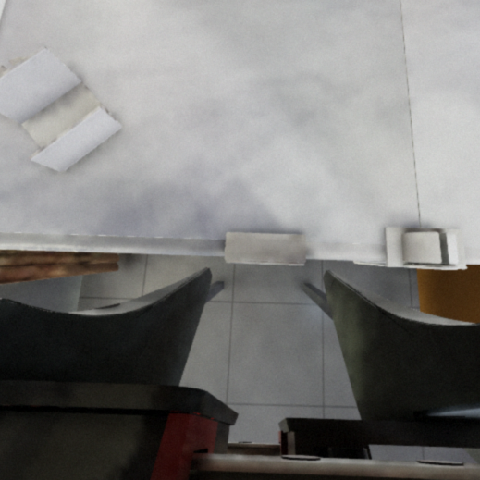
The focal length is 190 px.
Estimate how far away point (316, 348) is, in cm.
133.2
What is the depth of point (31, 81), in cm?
14.8
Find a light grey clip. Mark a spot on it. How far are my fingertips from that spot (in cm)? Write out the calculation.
Where the fingertips would meet: pixel (267, 268), depth ≈ 14.2 cm
Light grey clip: pixel (277, 252), depth ≈ 14.4 cm
Ahead = object depth - fingertip depth = 14.4 - 14.2 = 0.2 cm
Right of the fingertips ≈ 0.8 cm
Down from the fingertips ≈ -1.1 cm
Straight-line distance = √(ahead² + right² + down²) = √(0.2² + 0.8² + (-1.1)²) = 1.4 cm
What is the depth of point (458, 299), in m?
1.108
